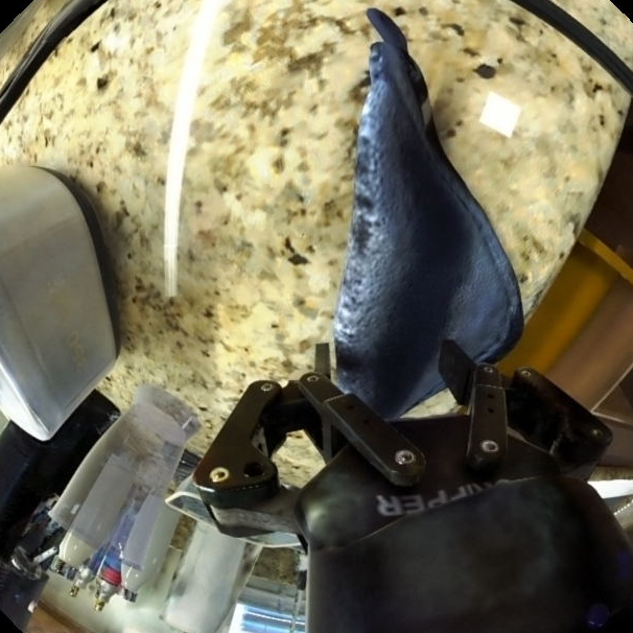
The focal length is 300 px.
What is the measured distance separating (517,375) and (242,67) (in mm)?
206

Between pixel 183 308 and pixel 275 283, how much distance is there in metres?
0.082

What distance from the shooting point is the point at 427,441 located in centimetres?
8.2

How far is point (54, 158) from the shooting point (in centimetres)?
15.4

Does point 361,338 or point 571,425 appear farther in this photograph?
point 361,338

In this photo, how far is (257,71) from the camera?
11.8 centimetres

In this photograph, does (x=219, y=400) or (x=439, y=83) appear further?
(x=219, y=400)

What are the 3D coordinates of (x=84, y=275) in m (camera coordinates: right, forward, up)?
(-0.159, 0.159, 0.029)

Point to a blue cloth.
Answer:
(400, 241)

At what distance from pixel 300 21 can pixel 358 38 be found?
0.032 metres

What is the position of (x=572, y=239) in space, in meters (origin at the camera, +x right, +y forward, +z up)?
(0.161, 0.134, 0.050)

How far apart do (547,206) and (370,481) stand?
17.2 cm

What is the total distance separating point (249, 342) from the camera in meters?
0.222

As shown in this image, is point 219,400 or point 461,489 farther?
point 219,400

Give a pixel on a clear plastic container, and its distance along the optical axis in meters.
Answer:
(125, 461), 0.209 meters

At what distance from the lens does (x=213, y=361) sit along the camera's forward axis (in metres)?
0.243

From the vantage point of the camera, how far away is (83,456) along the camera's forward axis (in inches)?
13.03

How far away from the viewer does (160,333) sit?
0.777 ft

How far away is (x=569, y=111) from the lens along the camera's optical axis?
3.67 inches
